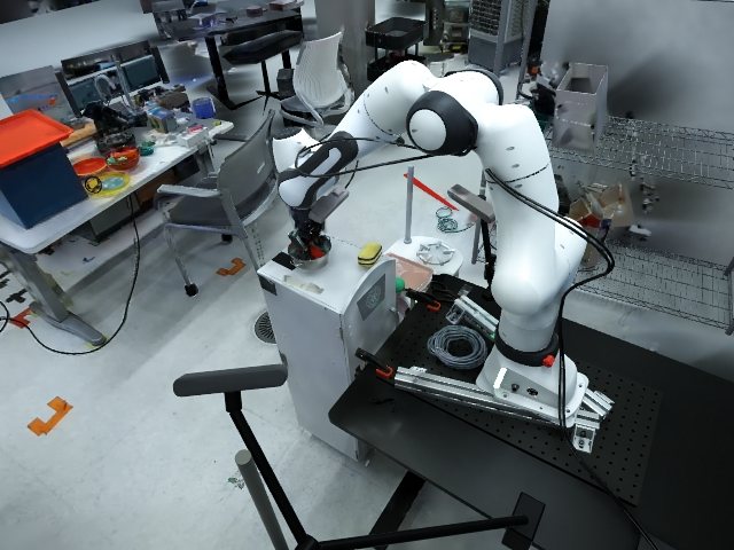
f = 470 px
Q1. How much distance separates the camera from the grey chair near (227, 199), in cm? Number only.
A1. 205

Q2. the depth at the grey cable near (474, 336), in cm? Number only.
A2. 125

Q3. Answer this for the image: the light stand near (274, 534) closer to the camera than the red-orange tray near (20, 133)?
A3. yep

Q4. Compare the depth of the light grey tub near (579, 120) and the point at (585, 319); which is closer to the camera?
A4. light grey tub near (579, 120)

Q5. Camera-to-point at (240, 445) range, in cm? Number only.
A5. 187

